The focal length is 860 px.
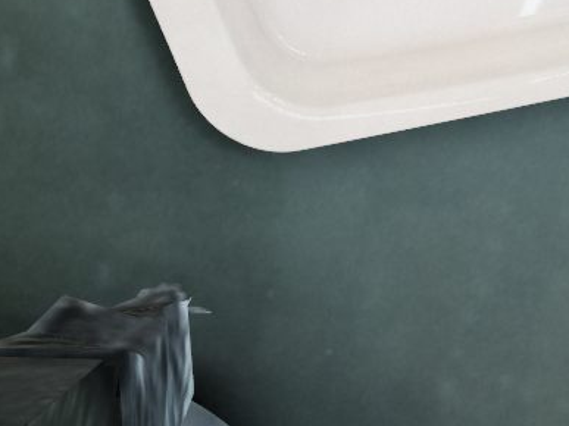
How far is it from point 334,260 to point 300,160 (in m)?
0.027

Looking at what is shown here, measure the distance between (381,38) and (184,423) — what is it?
9.1 centimetres

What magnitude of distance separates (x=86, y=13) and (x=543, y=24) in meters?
0.092

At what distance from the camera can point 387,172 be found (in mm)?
192

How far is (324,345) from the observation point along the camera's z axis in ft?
0.702

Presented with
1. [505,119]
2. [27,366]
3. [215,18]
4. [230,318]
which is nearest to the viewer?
[27,366]

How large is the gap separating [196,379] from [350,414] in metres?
0.041

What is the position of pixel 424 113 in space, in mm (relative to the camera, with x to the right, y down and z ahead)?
(28, -20, 172)

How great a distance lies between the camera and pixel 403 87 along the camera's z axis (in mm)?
171

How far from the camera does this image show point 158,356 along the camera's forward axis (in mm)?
83

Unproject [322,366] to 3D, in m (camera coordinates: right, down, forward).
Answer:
(0.010, 0.039, 0.217)

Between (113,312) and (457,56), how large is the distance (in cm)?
11.1

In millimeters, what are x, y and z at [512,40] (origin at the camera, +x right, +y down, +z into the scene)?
(46, -35, 172)

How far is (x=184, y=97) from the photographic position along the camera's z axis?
0.603ft

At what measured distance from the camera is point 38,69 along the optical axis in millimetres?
181

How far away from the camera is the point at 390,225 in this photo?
0.650 feet

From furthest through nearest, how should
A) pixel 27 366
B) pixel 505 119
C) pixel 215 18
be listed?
pixel 505 119 → pixel 215 18 → pixel 27 366

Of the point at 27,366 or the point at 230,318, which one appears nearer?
the point at 27,366

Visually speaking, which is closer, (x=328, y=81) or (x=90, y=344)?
(x=90, y=344)

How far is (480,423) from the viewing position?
22.6cm

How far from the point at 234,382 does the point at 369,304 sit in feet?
0.134

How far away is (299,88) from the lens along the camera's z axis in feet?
0.568

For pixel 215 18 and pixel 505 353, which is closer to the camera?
pixel 215 18
